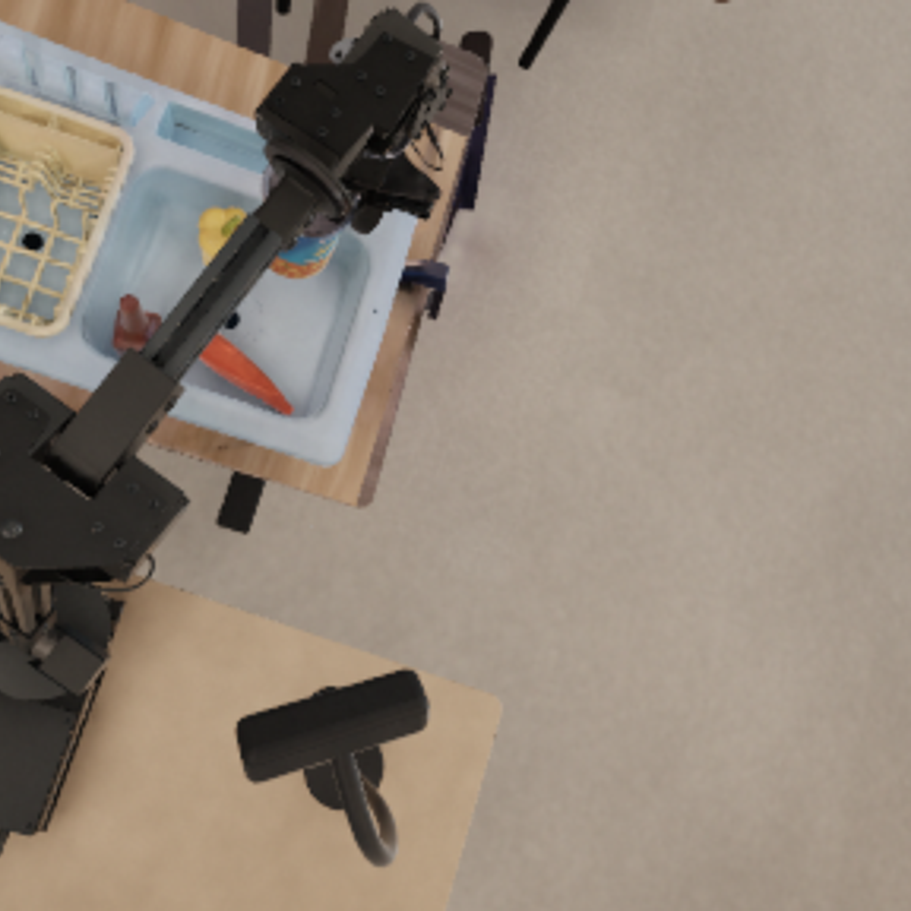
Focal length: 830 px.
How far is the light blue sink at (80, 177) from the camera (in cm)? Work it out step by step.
Real span ~ 26.3 cm
Endpoints: (8, 363), (123, 69)
Span in pixels = sqrt((123 - 8)**2 + (363 - 69)**2) = 316 px
Distance from the camera = focal length * real span / span in pixels = 830 * 26.3 / 316 = 69.1 cm
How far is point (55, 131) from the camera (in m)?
0.658
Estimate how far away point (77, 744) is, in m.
0.681
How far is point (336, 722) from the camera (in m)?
0.395
